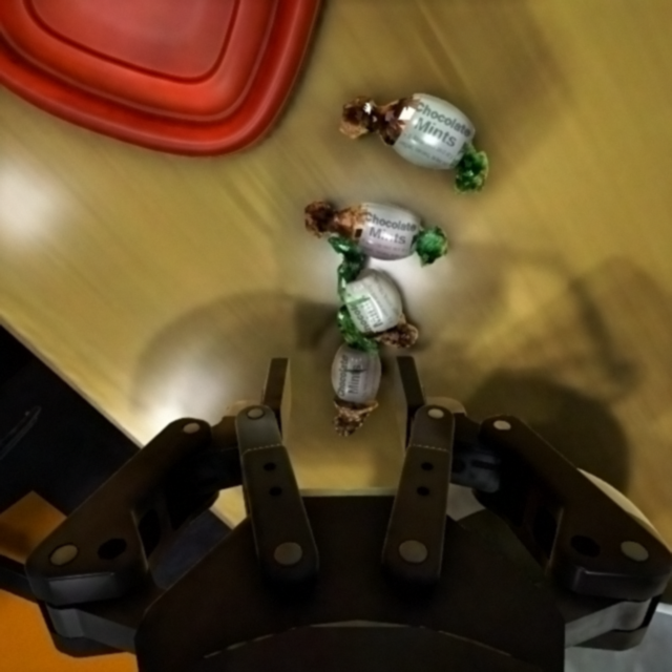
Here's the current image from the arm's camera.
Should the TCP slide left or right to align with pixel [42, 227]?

left

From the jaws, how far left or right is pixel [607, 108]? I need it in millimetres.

right: 91 millimeters

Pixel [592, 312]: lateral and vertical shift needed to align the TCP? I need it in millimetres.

right: 102 millimeters, then up: 21 millimeters

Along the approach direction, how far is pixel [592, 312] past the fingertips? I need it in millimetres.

16 millimeters

